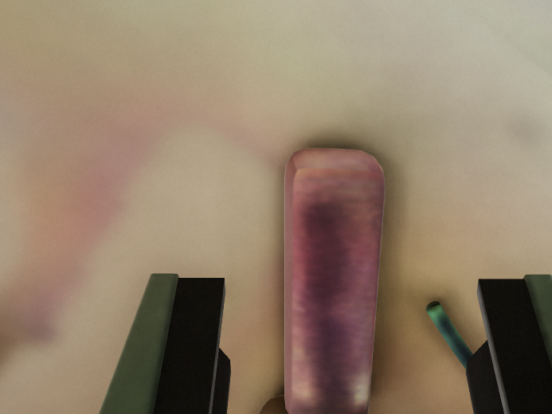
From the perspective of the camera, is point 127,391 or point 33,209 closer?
point 127,391

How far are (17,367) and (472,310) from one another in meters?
0.100

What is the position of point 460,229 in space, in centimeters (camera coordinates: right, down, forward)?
(3.6, 0.4, 18.1)

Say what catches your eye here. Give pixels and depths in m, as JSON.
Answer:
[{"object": "pink bar", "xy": [334, 231], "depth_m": 0.170}]

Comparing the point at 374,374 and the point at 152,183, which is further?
the point at 374,374

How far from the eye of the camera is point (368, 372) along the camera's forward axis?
192mm

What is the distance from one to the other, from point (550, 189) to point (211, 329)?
0.246ft

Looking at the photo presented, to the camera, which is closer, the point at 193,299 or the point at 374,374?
the point at 193,299

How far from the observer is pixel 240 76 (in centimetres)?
16.3

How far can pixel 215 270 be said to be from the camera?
0.188 meters

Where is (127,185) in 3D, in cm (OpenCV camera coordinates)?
(-2.8, -0.4, 17.7)

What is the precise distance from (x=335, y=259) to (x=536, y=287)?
4.2cm

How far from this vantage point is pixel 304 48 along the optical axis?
15.9cm

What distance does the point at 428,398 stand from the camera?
20.8 cm

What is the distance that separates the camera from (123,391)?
0.128 m

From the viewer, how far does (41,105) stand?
0.167m

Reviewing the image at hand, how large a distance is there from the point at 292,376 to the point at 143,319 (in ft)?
0.200

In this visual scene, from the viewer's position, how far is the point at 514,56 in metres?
0.159
